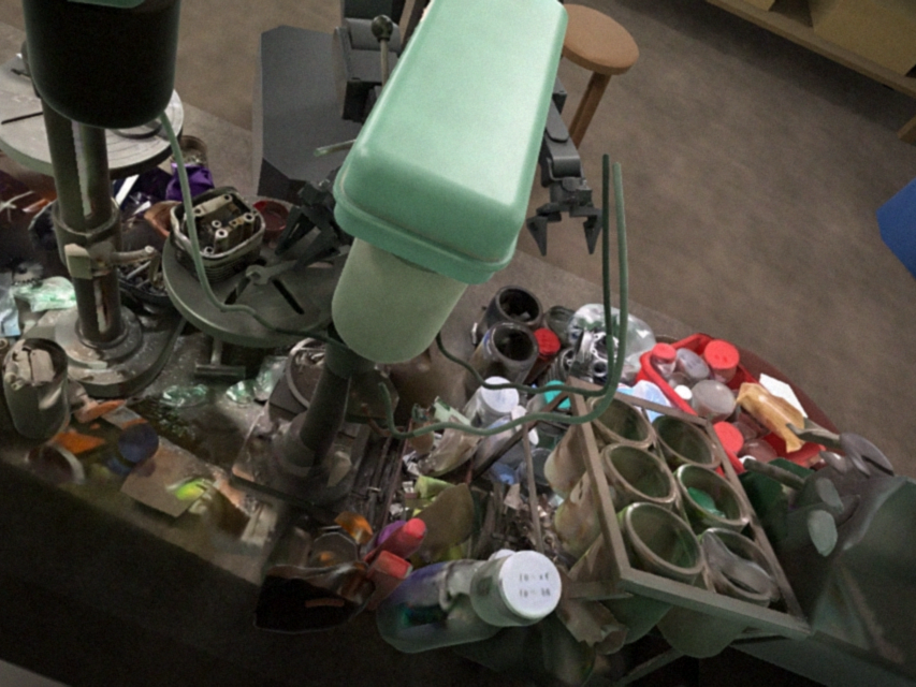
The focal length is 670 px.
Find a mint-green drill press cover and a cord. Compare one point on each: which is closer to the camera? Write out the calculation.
Mint-green drill press cover: pixel (448, 120), depth: about 62.1 cm
Cord: pixel (387, 396), depth: about 92.6 cm
Depths: 62.1 < 92.6
Answer: mint-green drill press cover
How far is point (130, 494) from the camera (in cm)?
126.0
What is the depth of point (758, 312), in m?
2.149
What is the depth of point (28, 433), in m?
1.260
